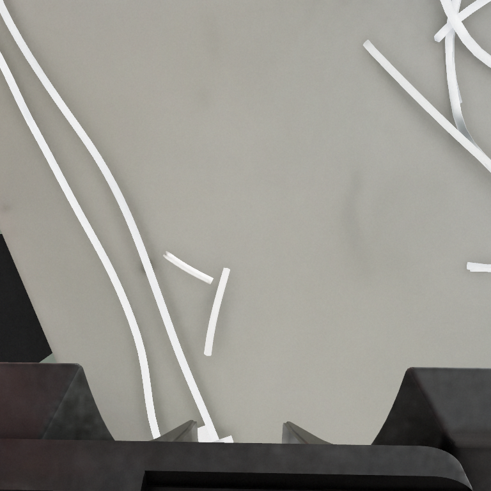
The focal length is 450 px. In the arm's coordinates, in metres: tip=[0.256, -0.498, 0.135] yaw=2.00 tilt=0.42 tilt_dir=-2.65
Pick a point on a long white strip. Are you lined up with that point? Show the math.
Long white strip: at (209, 432)
Spot straight below the gripper: (244, 343)
Gap right in the image ≈ -0.019 m
Gap up in the image ≈ -0.049 m
Image right, in the arm's axes = (cos(yaw), sin(yaw)) = (cos(2.00), sin(2.00)) = (-0.416, 0.909)
Image up, in the arm's axes = (-sin(yaw), cos(yaw)) = (-0.909, -0.416)
Move = gap right × image right + gap up × image up = -0.019 × (-0.416, 0.909) + (-0.049) × (-0.909, -0.416) = (0.052, 0.003) m
Goal = tip + move = (0.256, -0.498) + (0.052, 0.003) = (0.308, -0.495) m
Distance to move = √(0.052² + 0.003²) = 0.052 m
Lined up (within 0.02 m)? 0.052 ≥ 0.02, so no
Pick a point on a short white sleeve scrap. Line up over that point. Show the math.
Short white sleeve scrap: at (201, 275)
Spot straight below the gripper: (244, 343)
Gap right in the image ≈ -0.025 m
Gap up in the image ≈ 0.040 m
Image right, in the arm's axes = (cos(yaw), sin(yaw)) = (cos(2.00), sin(2.00)) = (-0.416, 0.909)
Image up, in the arm's axes = (-sin(yaw), cos(yaw)) = (-0.909, -0.416)
Move = gap right × image right + gap up × image up = -0.025 × (-0.416, 0.909) + 0.040 × (-0.909, -0.416) = (-0.026, -0.039) m
Goal = tip + move = (0.256, -0.498) + (-0.026, -0.039) = (0.230, -0.537) m
Distance to move = √((-0.026)² + (-0.039)²) = 0.047 m
Lined up already (within 0.02 m)? 0.047 ≥ 0.02, so no
